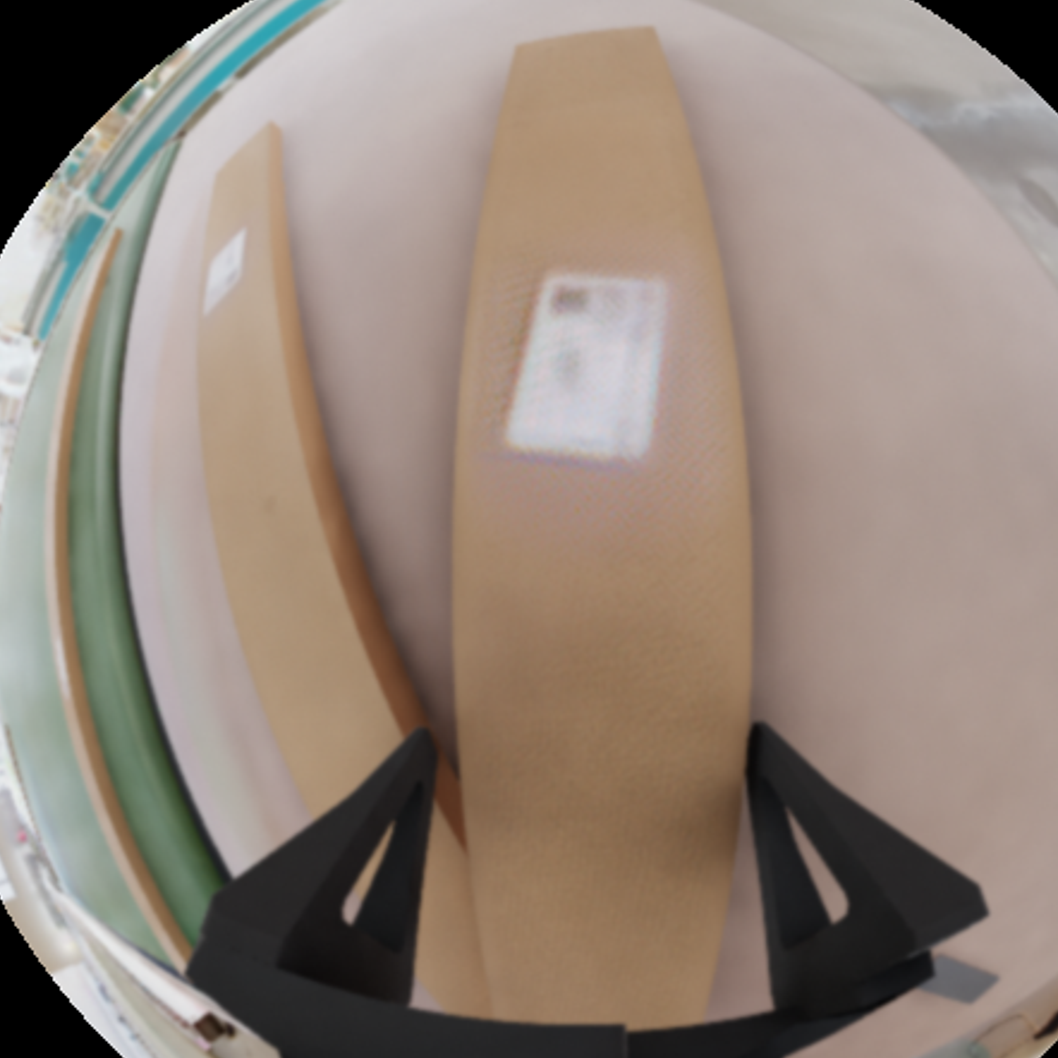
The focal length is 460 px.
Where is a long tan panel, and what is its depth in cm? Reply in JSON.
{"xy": [578, 487], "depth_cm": 11.9}
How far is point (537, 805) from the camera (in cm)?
12.0
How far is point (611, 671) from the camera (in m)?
0.117
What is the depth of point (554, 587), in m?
0.120
